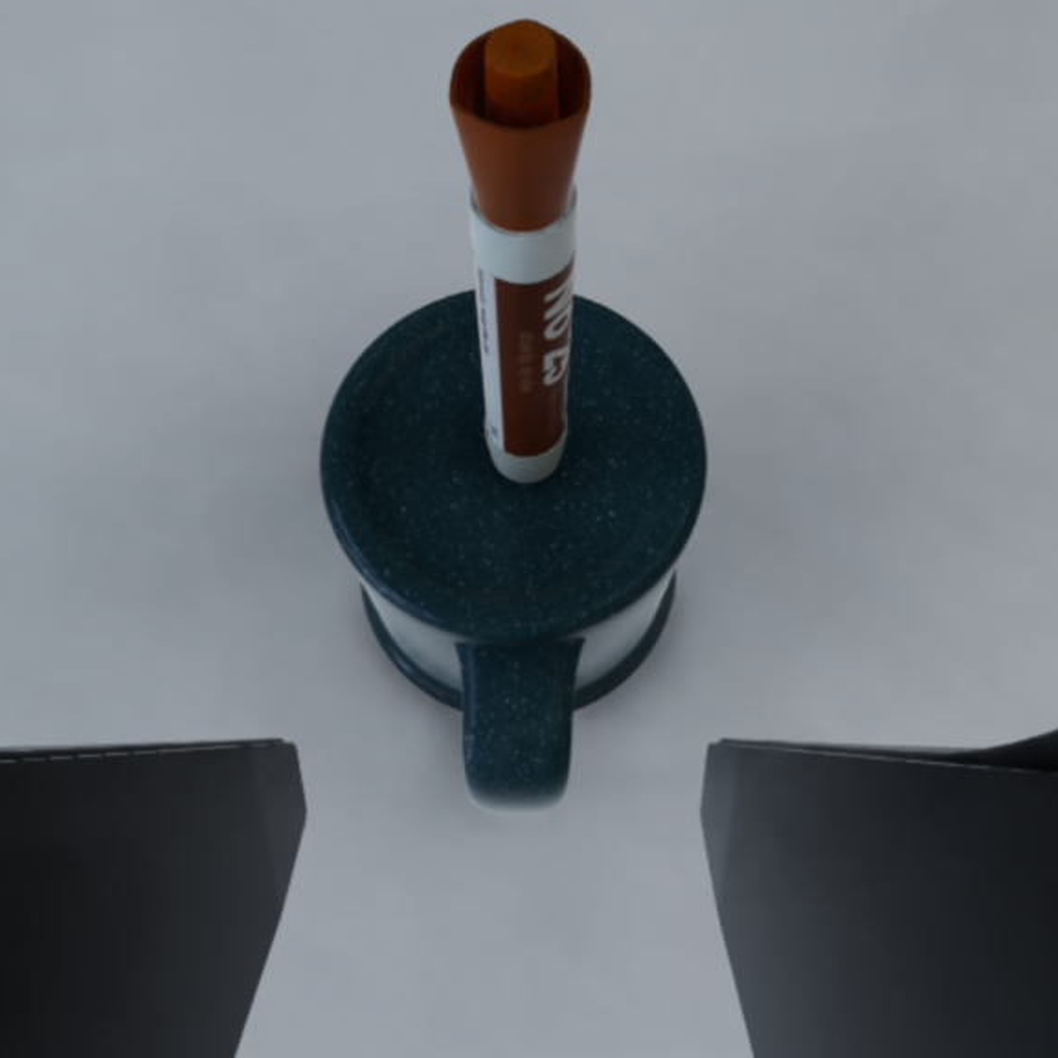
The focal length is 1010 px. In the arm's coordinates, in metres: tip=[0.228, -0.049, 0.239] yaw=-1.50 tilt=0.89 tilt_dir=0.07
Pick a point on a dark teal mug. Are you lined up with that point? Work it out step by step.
Dark teal mug: pixel (594, 590)
Spot straight below the gripper: (521, 852)
Offset right in the image ≈ 0.018 m
Offset up in the image ≈ 0.054 m
Image right, in the arm's axes = (cos(yaw), sin(yaw)) = (cos(-1.50), sin(-1.50)) = (0.071, -0.997)
Image up, in the arm's axes = (-sin(yaw), cos(yaw)) = (0.997, 0.071)
Move = offset right × image right + offset up × image up = 0.018 × (0.071, -0.997) + 0.054 × (0.997, 0.071) = (0.055, -0.014) m
Goal = tip + move = (0.228, -0.049) + (0.055, -0.014) = (0.283, -0.063) m
Distance to move = √(0.055² + (-0.014)²) = 0.057 m
Lined up (within 0.02 m)? 0.057 ≥ 0.02, so no
